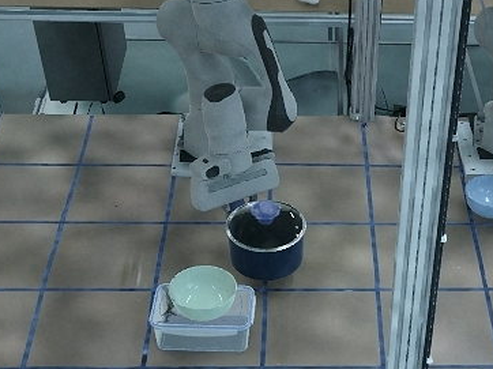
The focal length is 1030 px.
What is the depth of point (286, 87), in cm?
221.7
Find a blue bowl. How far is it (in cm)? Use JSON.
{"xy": [480, 194], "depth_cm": 252.7}
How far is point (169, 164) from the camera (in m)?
2.607
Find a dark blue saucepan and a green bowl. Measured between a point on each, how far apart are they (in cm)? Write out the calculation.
Dark blue saucepan: at (281, 260), depth: about 218.0 cm
Green bowl: at (206, 302), depth: about 208.6 cm
Difference across the image: about 16.8 cm
Depth difference = 218.0 - 208.6 = 9.4 cm
Straight-line distance = sqrt(difference across the image^2 + depth difference^2) = sqrt(16.8^2 + 9.4^2) = 19.3 cm
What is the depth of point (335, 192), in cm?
253.8
